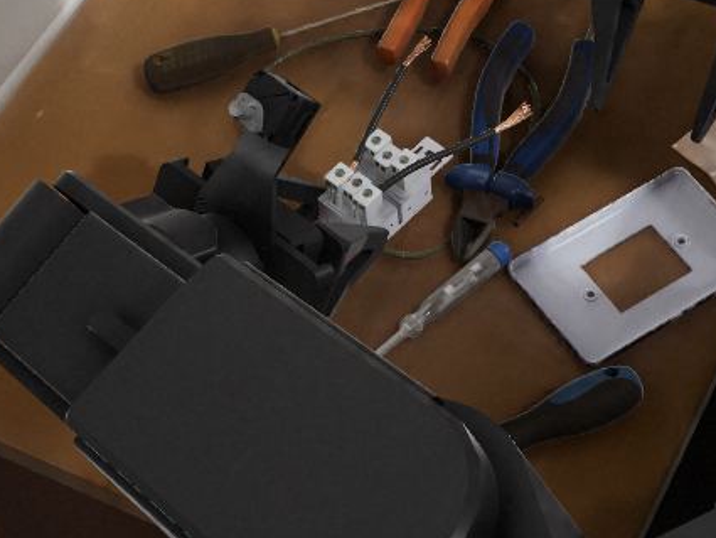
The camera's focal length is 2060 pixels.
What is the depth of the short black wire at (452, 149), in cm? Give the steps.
Actual size ≈ 8.7 cm
Edge pixels: (379, 189), (530, 108)
Size in the image = √((530 - 379)² + (189 - 108)²) = 171 px
Distance from the camera = focal length × actual size / size in the image = 2060 × 8.7 / 171 = 104.8 cm
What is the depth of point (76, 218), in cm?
82.1
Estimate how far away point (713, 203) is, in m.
1.123
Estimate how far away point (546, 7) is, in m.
1.224
